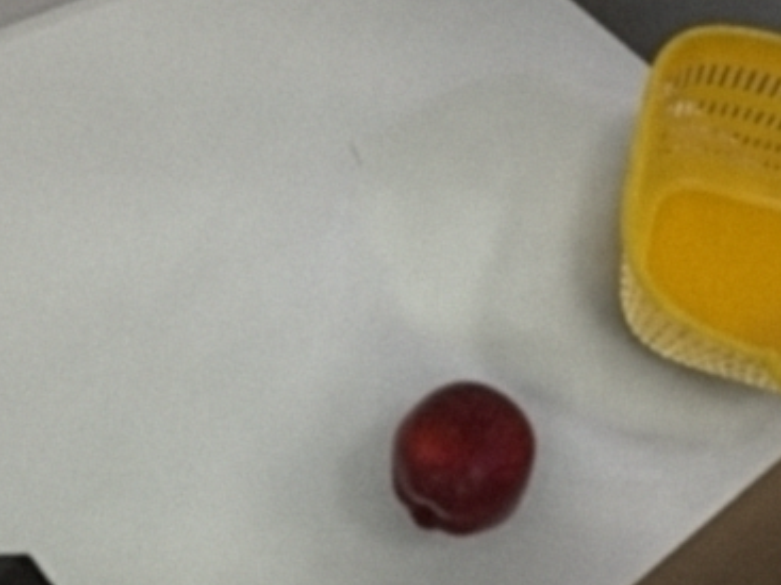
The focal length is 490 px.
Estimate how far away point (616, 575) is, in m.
0.251
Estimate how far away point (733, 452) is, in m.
0.275
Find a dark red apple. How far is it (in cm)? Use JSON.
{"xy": [464, 452], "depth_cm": 20.4}
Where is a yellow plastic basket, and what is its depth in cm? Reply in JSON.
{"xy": [779, 320], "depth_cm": 29.4}
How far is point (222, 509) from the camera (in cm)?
26.2
